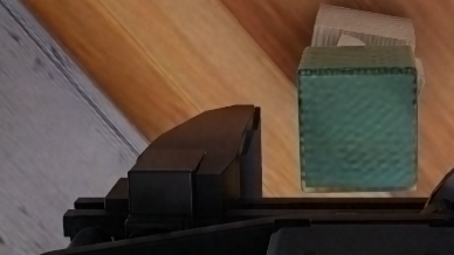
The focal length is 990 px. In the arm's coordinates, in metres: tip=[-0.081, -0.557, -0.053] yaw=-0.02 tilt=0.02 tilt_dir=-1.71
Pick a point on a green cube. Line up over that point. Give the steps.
Green cube: pixel (382, 109)
Spot straight below the gripper: (369, 118)
Offset right in the picture ≈ 0.003 m
Offset up in the picture ≈ 0.002 m
Picture right, in the arm's axes = (cos(yaw), sin(yaw)) = (cos(-0.02), sin(-0.02)) = (1.000, -0.020)
Picture up, in the arm's axes = (-sin(yaw), cos(yaw)) = (0.020, 1.000)
Move = offset right · picture right + offset up · picture up = 0.003 · (1.000, -0.020) + 0.002 · (0.020, 1.000) = (0.003, 0.002) m
Goal = tip + move = (-0.081, -0.557) + (0.003, 0.002) = (-0.078, -0.555) m
Length of the move = √(0.003² + 0.002²) = 0.004 m
Lined up already (within 0.02 m)? 0.004 < 0.02, so yes
